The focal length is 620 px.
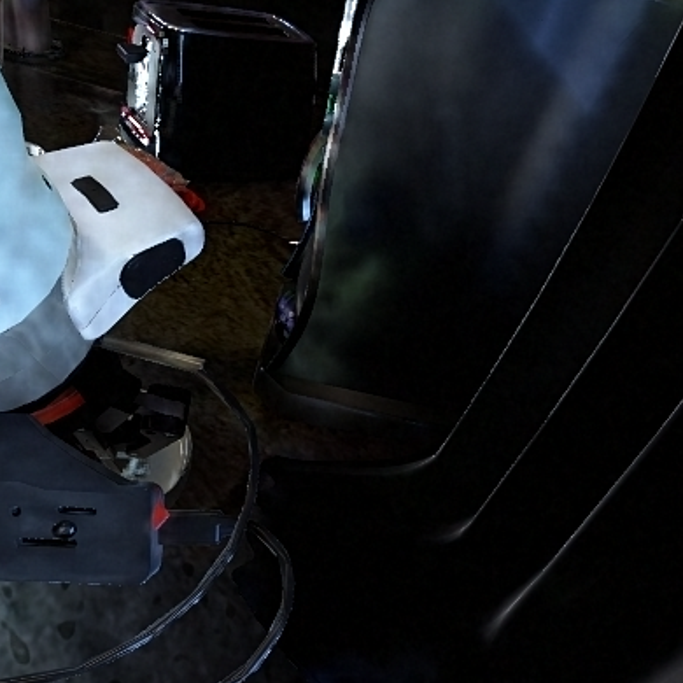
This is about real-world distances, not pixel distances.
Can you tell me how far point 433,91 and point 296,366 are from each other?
0.806 feet

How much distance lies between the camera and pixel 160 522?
0.730ft

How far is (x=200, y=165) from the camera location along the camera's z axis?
847mm

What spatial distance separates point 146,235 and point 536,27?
0.265 m

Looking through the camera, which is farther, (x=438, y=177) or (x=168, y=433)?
(x=438, y=177)

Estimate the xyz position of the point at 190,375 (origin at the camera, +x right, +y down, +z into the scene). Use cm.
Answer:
(-13.8, 3.2, 56.3)

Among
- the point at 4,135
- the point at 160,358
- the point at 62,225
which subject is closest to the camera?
the point at 4,135

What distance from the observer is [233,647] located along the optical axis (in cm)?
37.8

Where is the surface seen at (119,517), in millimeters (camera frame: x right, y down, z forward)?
(-79, 63, 218)

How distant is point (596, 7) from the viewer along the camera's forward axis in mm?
360

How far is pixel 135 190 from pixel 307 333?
0.266 meters

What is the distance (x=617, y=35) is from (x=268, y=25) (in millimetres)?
631

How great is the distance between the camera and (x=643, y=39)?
36.8 centimetres

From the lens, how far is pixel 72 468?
220mm

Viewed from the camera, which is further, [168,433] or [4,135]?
[168,433]

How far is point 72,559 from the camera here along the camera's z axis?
0.215m

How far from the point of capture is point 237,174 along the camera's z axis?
88.2 cm
